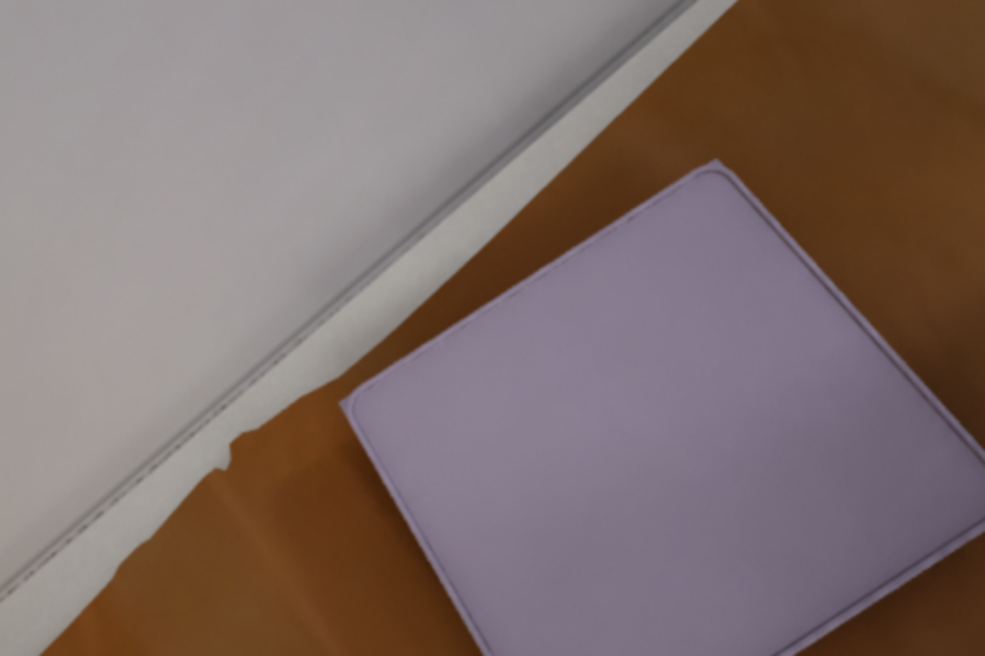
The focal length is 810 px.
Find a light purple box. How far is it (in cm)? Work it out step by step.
Location: (664, 356)
Edges: (451, 602), (873, 327)
Size in pixels = sqrt((873 - 451)^2 + (602 - 327)^2) = 504 px
Physical size ≈ 15.3 cm
Depth = focal length * physical size / size in pixels = 810 * 15.3 / 504 = 24.6 cm
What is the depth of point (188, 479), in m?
0.336
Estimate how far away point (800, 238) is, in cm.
31.4
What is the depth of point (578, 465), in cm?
25.1
